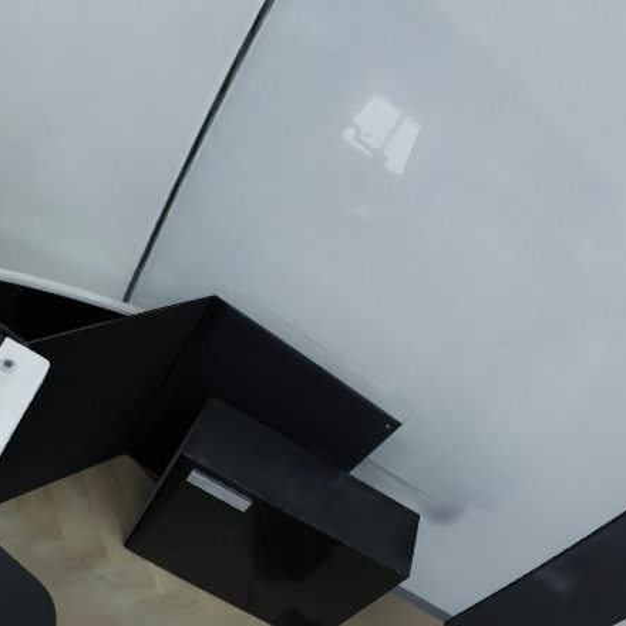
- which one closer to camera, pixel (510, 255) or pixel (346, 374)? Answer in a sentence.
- Pixel (510, 255) is closer to the camera.
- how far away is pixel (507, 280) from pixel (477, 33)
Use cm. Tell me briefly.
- About 44.2 cm.
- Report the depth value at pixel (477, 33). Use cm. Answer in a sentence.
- It's about 98.2 cm away.
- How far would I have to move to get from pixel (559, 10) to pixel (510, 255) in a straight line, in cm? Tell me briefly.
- ~43.6 cm
